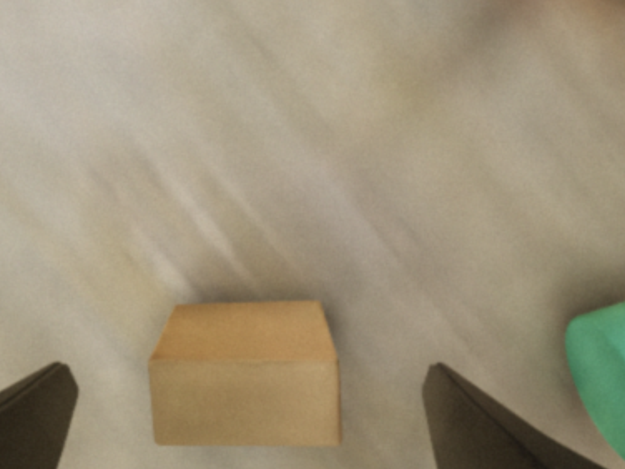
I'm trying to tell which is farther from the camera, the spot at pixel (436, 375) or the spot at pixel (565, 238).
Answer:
The spot at pixel (565, 238).
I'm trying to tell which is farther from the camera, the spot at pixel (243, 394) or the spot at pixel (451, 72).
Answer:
The spot at pixel (451, 72).
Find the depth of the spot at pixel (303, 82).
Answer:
About 137 millimetres.
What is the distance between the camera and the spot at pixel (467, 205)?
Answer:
About 145 millimetres.
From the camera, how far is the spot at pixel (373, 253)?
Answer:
About 146 millimetres.
